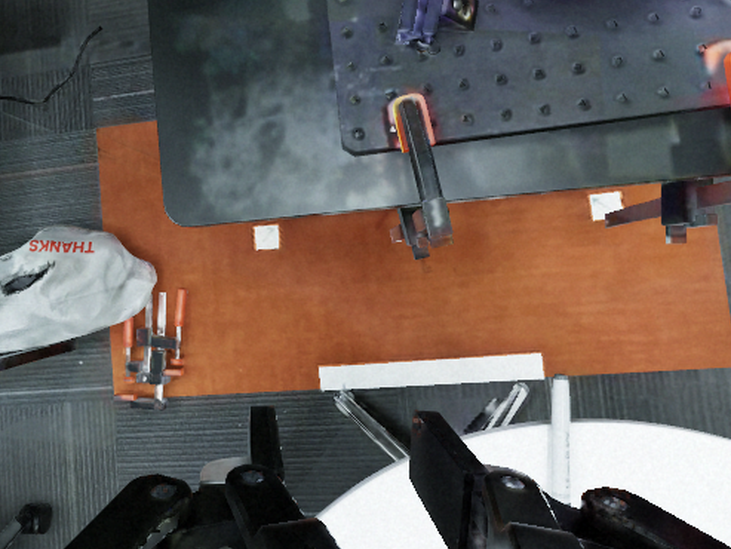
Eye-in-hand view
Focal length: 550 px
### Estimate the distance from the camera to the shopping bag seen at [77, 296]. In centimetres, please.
Looks like 93.0 cm.

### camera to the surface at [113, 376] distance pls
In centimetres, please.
It's 112.7 cm away.

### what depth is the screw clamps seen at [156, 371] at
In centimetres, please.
That's 107.0 cm.

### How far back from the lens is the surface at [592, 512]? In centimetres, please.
I'd say 12.6 cm.

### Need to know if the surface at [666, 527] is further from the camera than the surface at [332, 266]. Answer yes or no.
No.

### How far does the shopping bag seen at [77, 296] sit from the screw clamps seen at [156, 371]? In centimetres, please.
Just about 23.4 cm.

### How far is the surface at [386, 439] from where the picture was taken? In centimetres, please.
110.9 cm.

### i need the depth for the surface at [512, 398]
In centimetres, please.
The depth is 114.3 cm.

